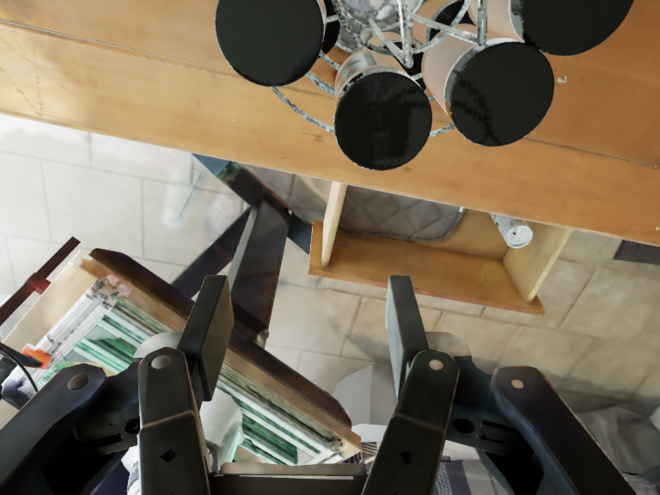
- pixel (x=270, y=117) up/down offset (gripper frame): down 2.2 centimeters
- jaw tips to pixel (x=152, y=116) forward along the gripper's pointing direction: 30.6 centimeters
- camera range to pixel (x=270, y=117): 43.0 centimeters
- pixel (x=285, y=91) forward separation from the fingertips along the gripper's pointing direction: 30.4 centimeters
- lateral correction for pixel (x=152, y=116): left
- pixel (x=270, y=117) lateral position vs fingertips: left 5.0 centimeters
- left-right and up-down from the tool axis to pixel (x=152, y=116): left 16.5 centimeters, down 2.2 centimeters
